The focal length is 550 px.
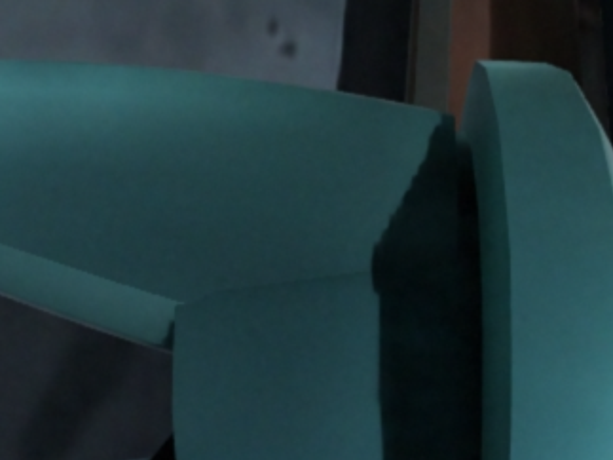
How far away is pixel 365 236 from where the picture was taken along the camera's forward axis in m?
0.087

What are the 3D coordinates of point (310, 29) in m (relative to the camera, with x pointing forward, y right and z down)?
(0.531, -0.002, -0.201)

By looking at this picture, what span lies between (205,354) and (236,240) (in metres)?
0.019

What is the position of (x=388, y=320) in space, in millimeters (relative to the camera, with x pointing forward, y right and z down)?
(82, 12, 14)

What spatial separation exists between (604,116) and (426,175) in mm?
930

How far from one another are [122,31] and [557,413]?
40.0 centimetres

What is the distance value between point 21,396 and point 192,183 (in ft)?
0.973

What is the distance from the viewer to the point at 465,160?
10.2 cm

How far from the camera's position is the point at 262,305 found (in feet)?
0.281

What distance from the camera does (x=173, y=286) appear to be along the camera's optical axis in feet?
0.288

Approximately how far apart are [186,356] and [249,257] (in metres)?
0.019

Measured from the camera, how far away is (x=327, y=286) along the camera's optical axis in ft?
0.281

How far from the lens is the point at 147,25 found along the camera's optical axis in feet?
1.294

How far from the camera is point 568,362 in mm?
61

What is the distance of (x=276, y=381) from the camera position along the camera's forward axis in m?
0.082

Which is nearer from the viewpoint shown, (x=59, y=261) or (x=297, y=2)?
(x=59, y=261)

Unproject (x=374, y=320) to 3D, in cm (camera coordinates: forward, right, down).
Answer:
(8.3, 1.0, 1.4)

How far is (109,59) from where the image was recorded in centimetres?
37.1

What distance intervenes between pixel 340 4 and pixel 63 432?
1.590 feet
